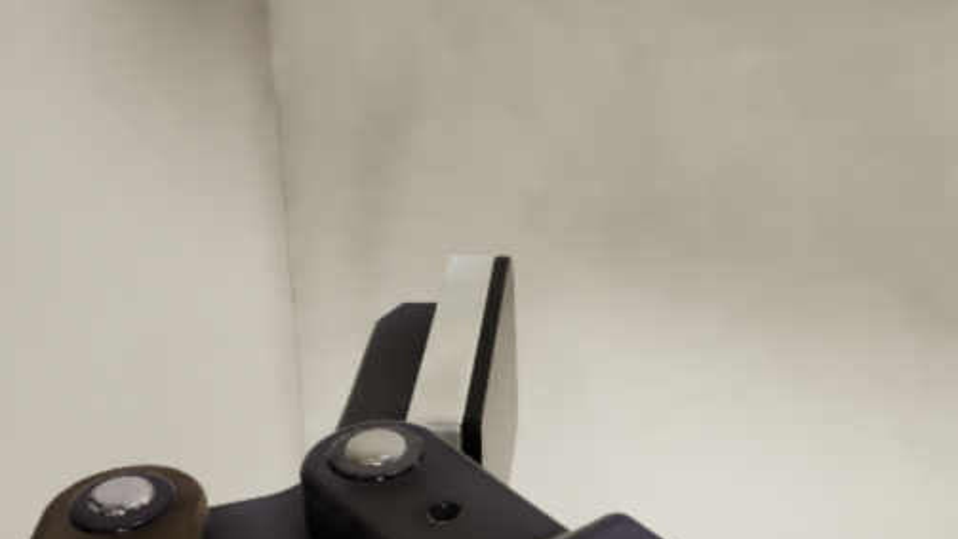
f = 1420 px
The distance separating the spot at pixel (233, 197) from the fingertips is 224 mm.
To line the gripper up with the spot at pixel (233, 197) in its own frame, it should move 128 mm to the left and 60 mm down.
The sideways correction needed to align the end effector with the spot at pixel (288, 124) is 84 mm to the left.
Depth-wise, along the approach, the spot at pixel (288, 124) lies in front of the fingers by 60 mm.
